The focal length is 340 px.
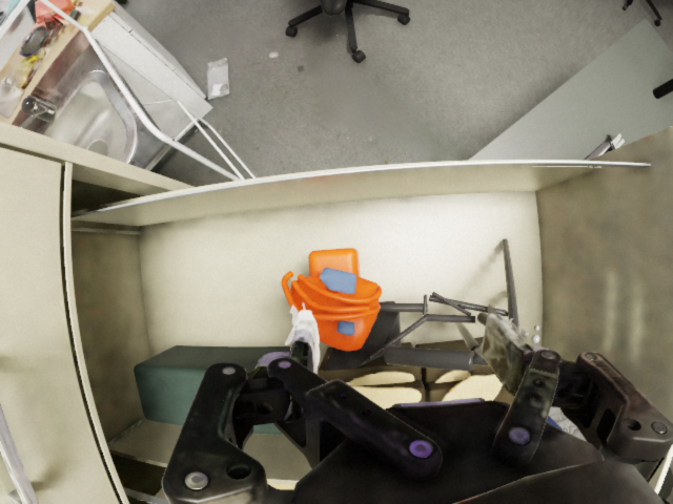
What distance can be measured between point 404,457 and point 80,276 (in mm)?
467

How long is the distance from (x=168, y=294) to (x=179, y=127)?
4.379 feet

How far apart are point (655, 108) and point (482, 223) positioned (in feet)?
2.90

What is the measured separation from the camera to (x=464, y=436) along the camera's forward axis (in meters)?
0.07

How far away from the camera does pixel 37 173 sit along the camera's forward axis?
0.538 feet

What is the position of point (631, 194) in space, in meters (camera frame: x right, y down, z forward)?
(0.285, -0.055, 0.236)

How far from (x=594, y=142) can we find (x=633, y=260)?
25.32 inches

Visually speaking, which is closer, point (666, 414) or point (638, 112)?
point (666, 414)

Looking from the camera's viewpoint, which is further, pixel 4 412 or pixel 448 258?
pixel 448 258

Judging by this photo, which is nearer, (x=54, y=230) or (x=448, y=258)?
(x=54, y=230)

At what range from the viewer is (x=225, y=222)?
0.49m

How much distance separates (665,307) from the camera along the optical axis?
194mm

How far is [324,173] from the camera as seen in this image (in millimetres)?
237

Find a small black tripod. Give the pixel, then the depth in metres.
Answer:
(411, 359), 0.269 metres

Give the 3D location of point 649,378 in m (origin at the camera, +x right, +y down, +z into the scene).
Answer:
(0.295, 0.120, 0.206)

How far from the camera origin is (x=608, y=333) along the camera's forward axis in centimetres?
28.1

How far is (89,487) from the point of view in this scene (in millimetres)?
163

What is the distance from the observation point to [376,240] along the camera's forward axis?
0.47m

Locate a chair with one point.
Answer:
(403, 18)
